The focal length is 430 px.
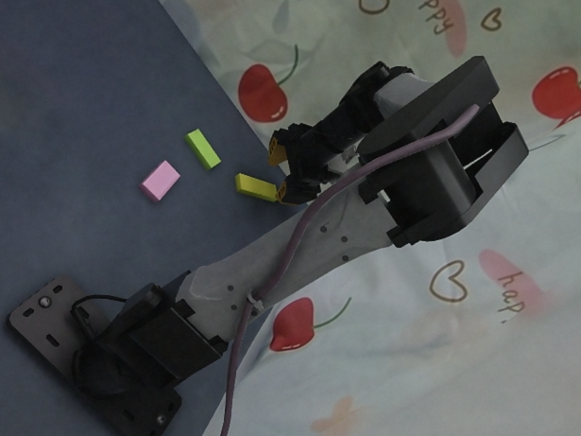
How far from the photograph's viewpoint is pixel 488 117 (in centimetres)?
36.3

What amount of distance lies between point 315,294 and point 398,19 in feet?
1.438

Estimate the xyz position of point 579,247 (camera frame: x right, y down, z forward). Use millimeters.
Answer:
(297, 30, 427)

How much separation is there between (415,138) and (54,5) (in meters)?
0.542

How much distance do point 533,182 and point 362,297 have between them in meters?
0.275

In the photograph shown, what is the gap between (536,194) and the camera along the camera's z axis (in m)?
0.507

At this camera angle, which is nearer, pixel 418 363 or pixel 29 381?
pixel 29 381

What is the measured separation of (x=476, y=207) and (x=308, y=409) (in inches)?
12.03

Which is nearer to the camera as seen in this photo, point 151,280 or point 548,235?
point 548,235

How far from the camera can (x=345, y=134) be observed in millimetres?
591

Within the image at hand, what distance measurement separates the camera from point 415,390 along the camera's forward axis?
0.432 meters

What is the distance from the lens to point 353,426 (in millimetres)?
427

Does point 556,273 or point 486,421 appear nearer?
point 486,421

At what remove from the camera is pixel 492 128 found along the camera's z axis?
36.6 centimetres

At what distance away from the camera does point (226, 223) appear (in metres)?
0.688

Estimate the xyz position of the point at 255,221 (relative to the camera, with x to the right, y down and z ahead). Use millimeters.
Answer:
(-60, 7, 744)

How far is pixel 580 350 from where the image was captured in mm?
350
